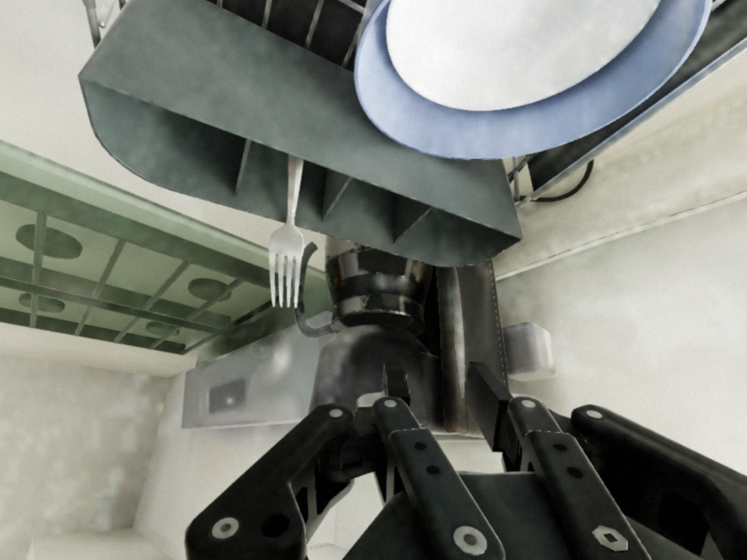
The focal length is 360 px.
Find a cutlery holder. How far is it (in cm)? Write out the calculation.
Location: (185, 125)
Endpoints: (94, 50), (503, 251)
Span in pixels = √((503 - 94)² + (251 - 50)²) = 456 px
True span ≈ 31.8 cm
Distance from the camera = focal length × true span / span in pixels = 360 × 31.8 / 456 = 25.1 cm
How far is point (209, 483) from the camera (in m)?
1.072
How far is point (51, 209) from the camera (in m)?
0.467
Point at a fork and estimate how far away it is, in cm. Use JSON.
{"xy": [291, 242], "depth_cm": 29.2}
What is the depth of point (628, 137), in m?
0.386
